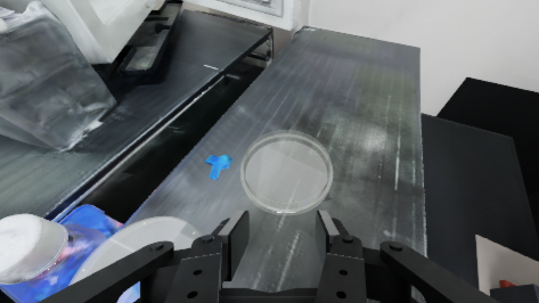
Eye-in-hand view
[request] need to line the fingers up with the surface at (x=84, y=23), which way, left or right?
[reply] left
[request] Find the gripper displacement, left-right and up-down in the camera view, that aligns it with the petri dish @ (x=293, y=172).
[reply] 8 millimeters to the right, 21 millimeters up
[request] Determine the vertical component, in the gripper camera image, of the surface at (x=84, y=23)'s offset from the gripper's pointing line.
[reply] 187 millimeters up
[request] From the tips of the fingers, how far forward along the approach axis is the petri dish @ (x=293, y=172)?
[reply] 87 millimeters
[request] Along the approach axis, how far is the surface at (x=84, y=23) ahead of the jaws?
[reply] 105 millimeters
